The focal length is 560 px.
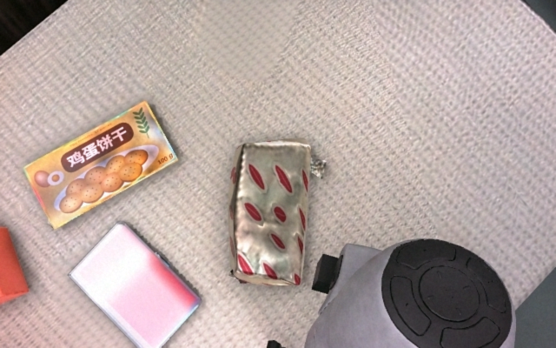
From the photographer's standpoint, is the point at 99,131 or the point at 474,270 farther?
the point at 99,131

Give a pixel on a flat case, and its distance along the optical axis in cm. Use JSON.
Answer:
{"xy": [146, 322], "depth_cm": 58.8}

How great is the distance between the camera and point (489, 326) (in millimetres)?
280

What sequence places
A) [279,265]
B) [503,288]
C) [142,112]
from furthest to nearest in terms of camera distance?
[142,112]
[279,265]
[503,288]

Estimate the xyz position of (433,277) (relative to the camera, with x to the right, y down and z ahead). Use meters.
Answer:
(0.082, 0.054, 0.295)

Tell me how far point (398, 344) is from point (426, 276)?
0.039m

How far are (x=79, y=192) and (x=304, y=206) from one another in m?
0.241

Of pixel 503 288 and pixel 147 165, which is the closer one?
pixel 503 288

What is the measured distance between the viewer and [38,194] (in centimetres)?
59.5

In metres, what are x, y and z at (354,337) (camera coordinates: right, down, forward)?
(0.043, 0.092, 0.315)

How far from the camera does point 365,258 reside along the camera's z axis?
0.455 m

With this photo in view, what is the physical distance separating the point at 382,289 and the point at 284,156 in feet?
1.055

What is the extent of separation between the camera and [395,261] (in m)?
0.302

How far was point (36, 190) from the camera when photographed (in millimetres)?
595

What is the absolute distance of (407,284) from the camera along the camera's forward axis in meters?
0.290

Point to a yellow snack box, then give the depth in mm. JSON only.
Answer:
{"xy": [86, 159], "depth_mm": 604}

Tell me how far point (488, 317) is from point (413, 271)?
4.3 cm

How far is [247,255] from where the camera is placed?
57.9 centimetres

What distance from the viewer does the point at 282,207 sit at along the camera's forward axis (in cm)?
59.0

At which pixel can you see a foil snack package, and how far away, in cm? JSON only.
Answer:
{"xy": [257, 190], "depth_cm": 59.0}
